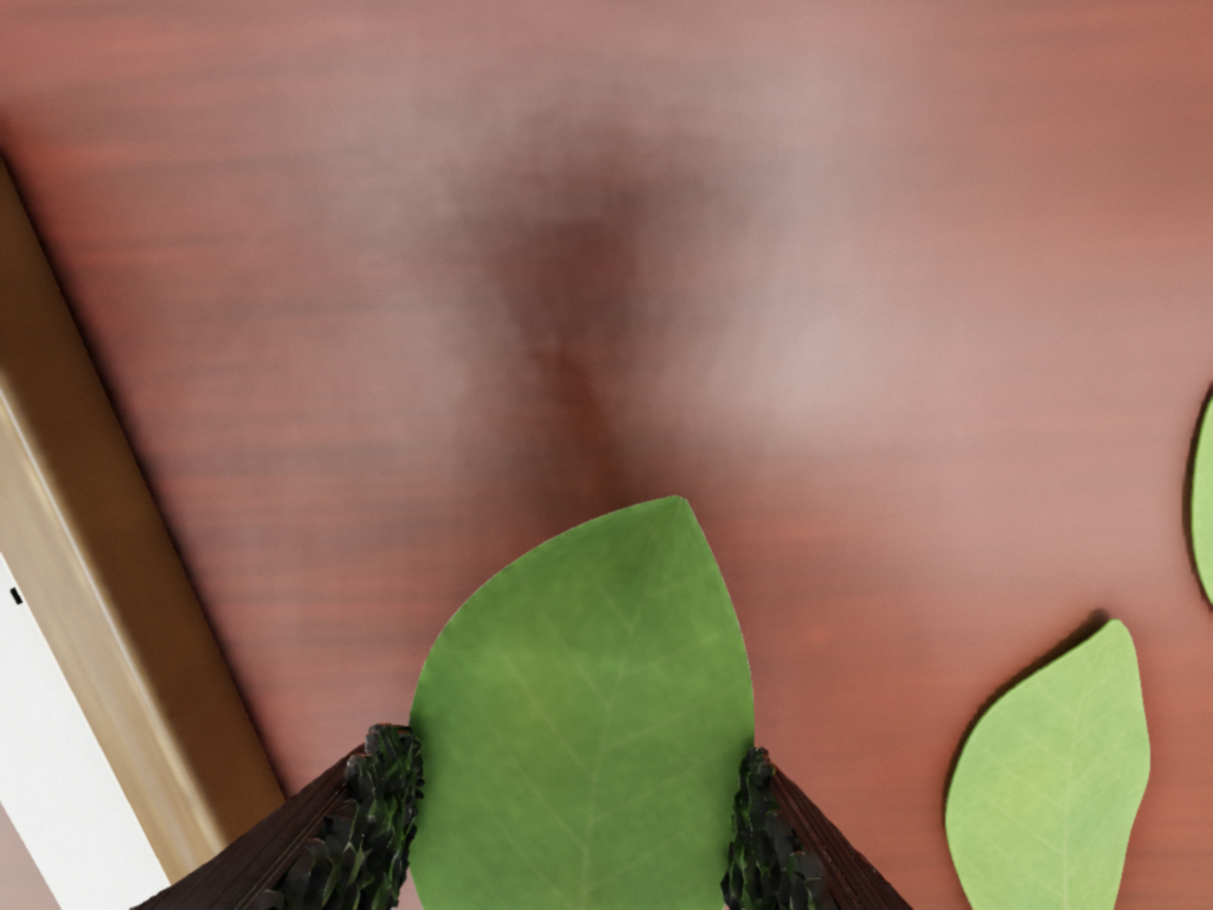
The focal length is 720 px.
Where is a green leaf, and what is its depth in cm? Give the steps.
Location: (1059, 818)
Edges: (957, 764), (1150, 764)
Size in pixels = 1150 − 957 = 193 px
Physical size ≈ 4.1 cm
Distance from the camera = focal length × physical size / size in pixels = 720 × 4.1 / 193 = 15.3 cm
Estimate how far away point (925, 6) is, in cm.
12.0
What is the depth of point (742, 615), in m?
0.150
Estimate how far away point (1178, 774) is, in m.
0.160
